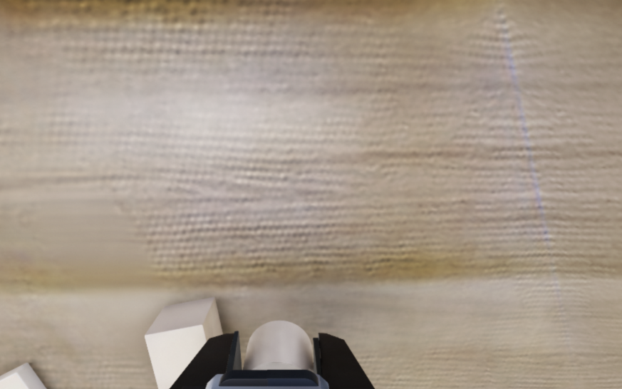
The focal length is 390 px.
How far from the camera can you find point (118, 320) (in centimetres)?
21.0

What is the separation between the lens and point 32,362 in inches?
8.33

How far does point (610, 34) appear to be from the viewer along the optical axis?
196 millimetres

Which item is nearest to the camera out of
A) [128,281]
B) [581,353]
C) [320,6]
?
[320,6]

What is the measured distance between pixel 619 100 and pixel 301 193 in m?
0.168

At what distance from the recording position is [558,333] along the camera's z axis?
225 mm

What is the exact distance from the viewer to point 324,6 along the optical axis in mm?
186

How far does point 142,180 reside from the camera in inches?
7.73

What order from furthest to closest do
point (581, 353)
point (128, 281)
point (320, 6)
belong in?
point (581, 353), point (128, 281), point (320, 6)

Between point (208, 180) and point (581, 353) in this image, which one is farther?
point (581, 353)

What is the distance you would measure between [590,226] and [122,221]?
249 mm

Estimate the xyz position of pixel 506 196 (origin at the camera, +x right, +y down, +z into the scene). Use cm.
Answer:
(10.3, 0.1, 20.8)

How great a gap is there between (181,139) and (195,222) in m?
0.044

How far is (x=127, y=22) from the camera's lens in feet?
0.597

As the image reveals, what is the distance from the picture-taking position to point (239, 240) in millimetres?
205

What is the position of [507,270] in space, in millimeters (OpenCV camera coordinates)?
(107, 41, 216)

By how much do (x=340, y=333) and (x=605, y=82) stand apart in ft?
0.618

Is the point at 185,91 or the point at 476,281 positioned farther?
the point at 476,281

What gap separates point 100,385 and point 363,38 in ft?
0.774

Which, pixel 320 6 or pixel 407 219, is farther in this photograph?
pixel 407 219

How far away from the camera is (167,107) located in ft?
0.624

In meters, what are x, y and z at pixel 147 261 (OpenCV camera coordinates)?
(-0.088, 0.036, 0.204)

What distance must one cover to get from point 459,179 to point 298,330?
0.113 m
